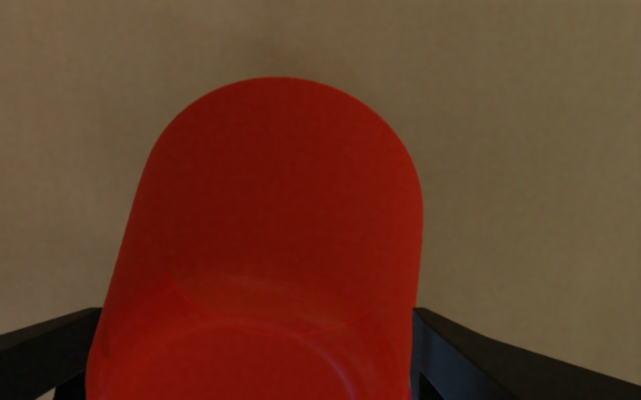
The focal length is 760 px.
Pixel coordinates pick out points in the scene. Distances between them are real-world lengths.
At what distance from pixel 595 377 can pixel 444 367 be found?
0.098 ft

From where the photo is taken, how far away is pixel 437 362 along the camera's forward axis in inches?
4.77

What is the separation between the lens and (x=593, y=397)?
3.21 inches

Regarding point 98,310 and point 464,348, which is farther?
point 98,310

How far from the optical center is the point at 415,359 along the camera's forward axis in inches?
5.70

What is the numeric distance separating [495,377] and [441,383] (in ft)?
0.096

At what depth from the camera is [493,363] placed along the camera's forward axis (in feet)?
0.321

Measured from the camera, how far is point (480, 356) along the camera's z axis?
103mm

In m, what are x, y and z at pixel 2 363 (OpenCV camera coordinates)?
(-0.044, 0.023, 0.106)

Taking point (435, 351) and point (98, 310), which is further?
point (98, 310)

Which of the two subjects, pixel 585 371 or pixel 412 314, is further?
pixel 412 314

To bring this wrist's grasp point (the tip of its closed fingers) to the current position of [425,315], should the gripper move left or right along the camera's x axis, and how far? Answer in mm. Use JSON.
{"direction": "right", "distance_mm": 31}

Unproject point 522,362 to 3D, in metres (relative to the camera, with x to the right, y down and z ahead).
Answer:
(0.026, 0.021, 0.098)

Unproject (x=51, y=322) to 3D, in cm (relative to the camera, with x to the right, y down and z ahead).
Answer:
(-4.6, 2.1, 13.1)

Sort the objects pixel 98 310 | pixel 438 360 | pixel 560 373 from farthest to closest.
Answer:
pixel 98 310
pixel 438 360
pixel 560 373

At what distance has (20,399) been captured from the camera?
4.39 inches

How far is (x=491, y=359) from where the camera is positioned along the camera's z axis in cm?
10.1

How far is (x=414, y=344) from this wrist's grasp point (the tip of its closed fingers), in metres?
0.031

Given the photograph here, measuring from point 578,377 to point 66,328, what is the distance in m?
0.083

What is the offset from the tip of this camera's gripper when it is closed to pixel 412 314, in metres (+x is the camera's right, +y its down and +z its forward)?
(0.030, -0.005, -0.005)

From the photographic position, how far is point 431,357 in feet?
0.413

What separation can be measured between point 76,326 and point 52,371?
0.012 m

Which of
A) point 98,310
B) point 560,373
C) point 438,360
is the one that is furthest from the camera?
point 98,310

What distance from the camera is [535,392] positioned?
0.274 ft
